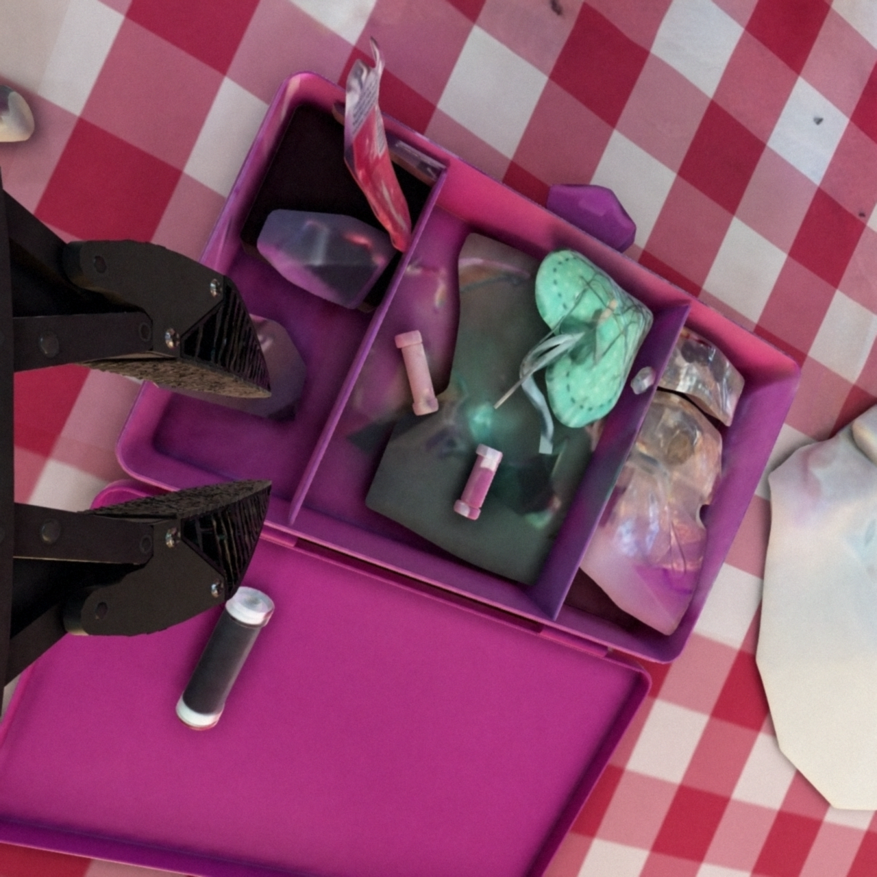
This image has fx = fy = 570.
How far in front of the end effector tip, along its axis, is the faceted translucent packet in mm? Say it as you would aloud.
thirty-eight millimetres

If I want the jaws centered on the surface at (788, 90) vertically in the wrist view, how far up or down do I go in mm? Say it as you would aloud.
up two hundred two millimetres

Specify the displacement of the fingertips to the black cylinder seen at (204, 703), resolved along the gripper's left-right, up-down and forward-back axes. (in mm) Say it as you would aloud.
left forty-three millimetres, down one hundred thirteen millimetres and forward thirty-nine millimetres

